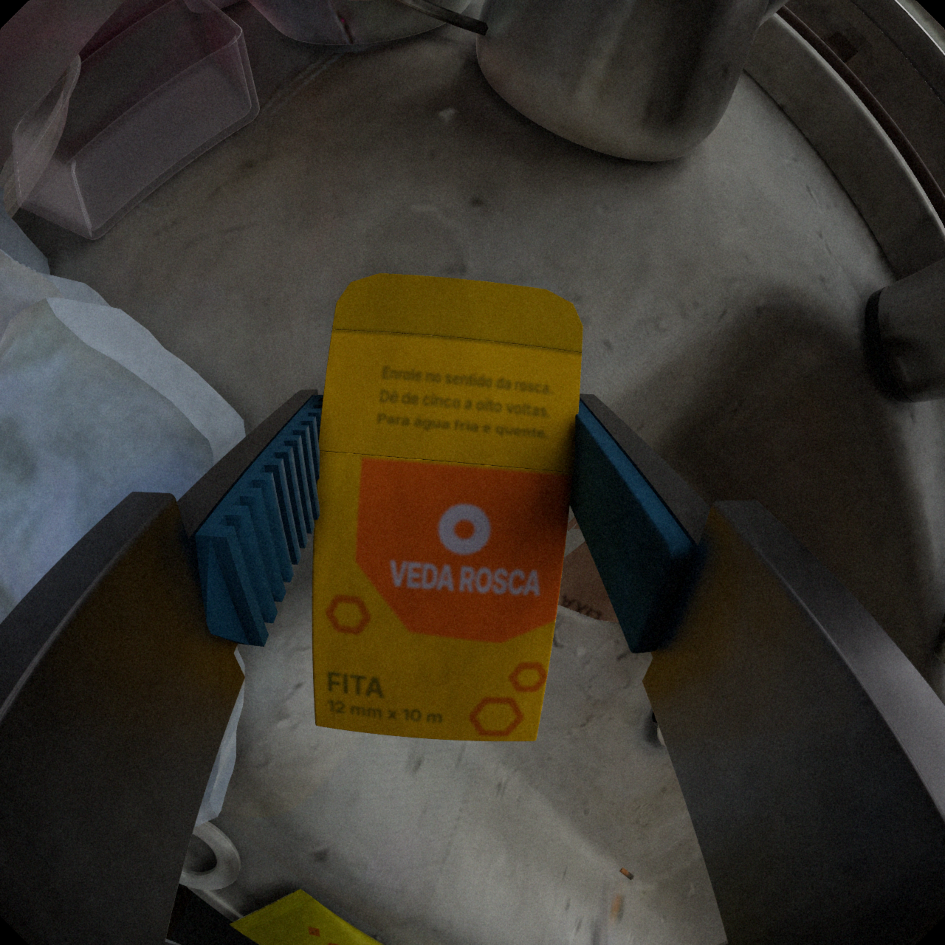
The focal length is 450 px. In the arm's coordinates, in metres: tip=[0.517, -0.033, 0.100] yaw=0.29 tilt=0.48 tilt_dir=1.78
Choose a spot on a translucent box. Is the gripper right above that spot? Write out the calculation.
Translucent box: pixel (190, 76)
Where the gripper would land: (440, 447)
Error right in the picture: about -0.090 m
Error up in the picture: about 0.123 m
Picture right, in the arm's axes = (cos(yaw), sin(yaw)) = (cos(0.29), sin(0.29)) = (0.958, 0.286)
Picture up, in the arm's axes = (-sin(yaw), cos(yaw)) = (-0.286, 0.958)
Move = error right * picture right + error up * picture up = -0.090 * (0.958, 0.286) + 0.123 * (-0.286, 0.958) = (-0.121, 0.092) m
New position = tip + move = (0.517, -0.033) + (-0.121, 0.092) = (0.396, 0.059) m
Distance to move = sqrt((-0.121)^2 + 0.092^2) = 0.152 m
Lined up (within 0.02 m)? 0.152 >= 0.02, so no
